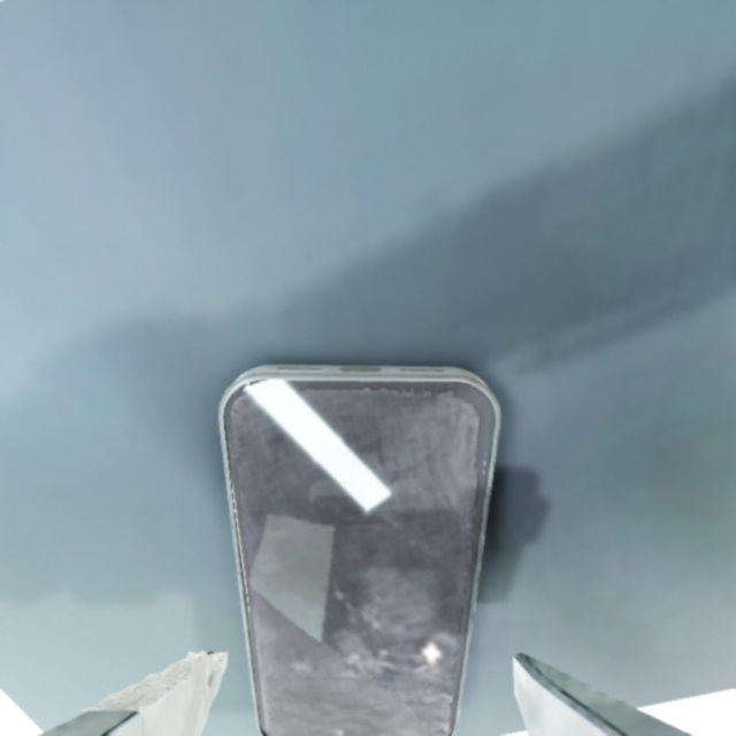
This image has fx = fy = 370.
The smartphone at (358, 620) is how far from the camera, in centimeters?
It's roughly 12.8 centimeters from the lens.
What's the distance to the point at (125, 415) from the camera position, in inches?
Around 4.6 inches.
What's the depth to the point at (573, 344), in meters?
Its depth is about 0.109 meters.
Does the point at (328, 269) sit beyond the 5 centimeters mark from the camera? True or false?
True.
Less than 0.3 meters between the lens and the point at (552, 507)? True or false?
True.
